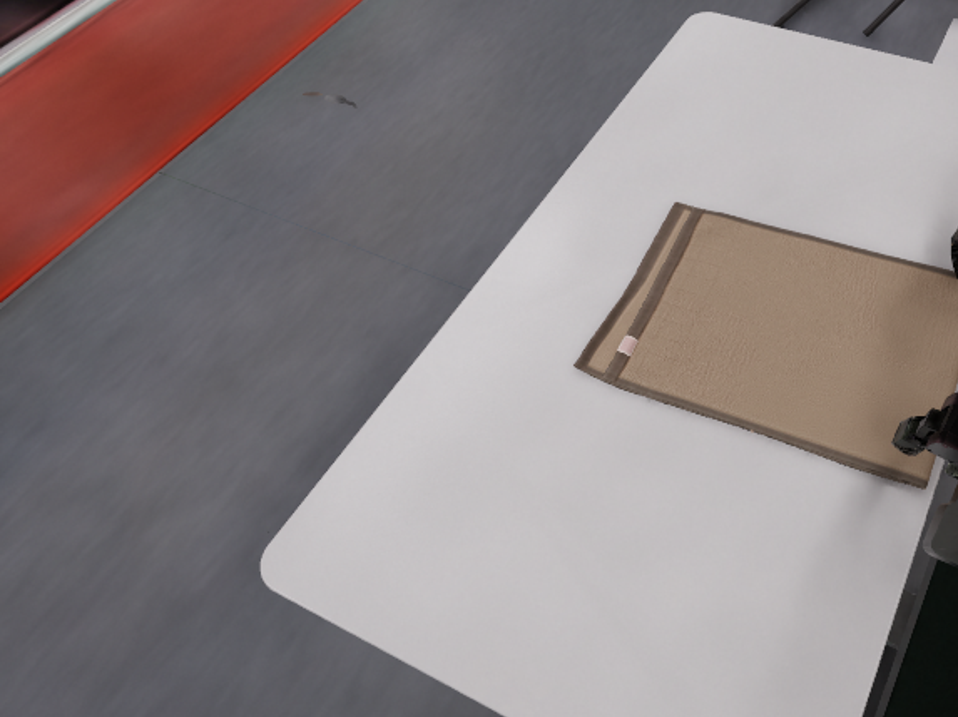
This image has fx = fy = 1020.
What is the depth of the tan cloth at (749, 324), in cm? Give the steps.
Physical span ≈ 40.1 cm
Opposite edges: (627, 288), (956, 385)
Span in the image = √((956 - 627)² + (385 - 288)²) = 343 px
Depth = focal length × physical span / span in the image = 1020 × 40.1 / 343 = 119.2 cm
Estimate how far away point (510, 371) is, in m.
1.211
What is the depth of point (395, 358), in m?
2.287
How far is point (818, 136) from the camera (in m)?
1.493
